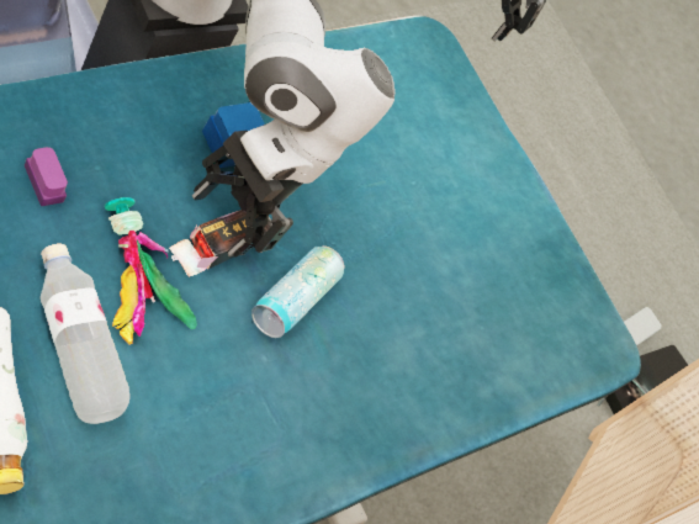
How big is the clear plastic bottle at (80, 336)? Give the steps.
Real span ≈ 21.5 cm
Opposite edges: (54, 257), (108, 420)
Span in pixels = √((108 - 54)² + (420 - 257)²) = 172 px
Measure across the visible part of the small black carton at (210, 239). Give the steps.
Real span ≈ 5.9 cm
Opposite edges: (203, 223), (220, 263)
Span in pixels = √((220 - 203)² + (263 - 223)²) = 43 px
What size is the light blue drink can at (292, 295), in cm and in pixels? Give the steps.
Real span ≈ 15.2 cm
Opposite edges: (260, 329), (336, 252)
Span in pixels = √((336 - 260)² + (329 - 252)²) = 108 px
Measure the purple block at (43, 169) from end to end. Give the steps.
Real span ≈ 7.5 cm
Opposite edges: (35, 149), (57, 203)
Span in pixels = √((57 - 35)² + (203 - 149)²) = 58 px
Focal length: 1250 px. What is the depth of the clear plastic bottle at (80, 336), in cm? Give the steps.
Distance from the camera = focal length × real span / span in pixels = 1250 × 21.5 / 172 = 156.2 cm
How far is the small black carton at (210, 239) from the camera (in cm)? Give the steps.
Distance from the camera = focal length × real span / span in pixels = 1250 × 5.9 / 43 = 171.5 cm
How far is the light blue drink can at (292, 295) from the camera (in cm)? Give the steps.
Distance from the camera = focal length × real span / span in pixels = 1250 × 15.2 / 108 = 175.9 cm
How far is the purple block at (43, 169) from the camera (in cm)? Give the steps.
Distance from the camera = focal length × real span / span in pixels = 1250 × 7.5 / 58 = 161.6 cm
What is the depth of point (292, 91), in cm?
146.5
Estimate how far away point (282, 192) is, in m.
1.604
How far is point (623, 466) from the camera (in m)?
2.445
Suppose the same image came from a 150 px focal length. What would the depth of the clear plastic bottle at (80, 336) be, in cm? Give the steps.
Distance from the camera = focal length × real span / span in pixels = 150 × 21.5 / 172 = 18.8 cm
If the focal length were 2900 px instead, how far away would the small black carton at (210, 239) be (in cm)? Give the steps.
Distance from the camera = focal length × real span / span in pixels = 2900 × 5.9 / 43 = 397.9 cm
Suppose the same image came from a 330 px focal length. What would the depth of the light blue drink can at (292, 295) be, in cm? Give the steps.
Distance from the camera = focal length × real span / span in pixels = 330 × 15.2 / 108 = 46.4 cm
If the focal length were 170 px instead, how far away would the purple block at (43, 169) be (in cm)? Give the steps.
Distance from the camera = focal length × real span / span in pixels = 170 × 7.5 / 58 = 22.0 cm
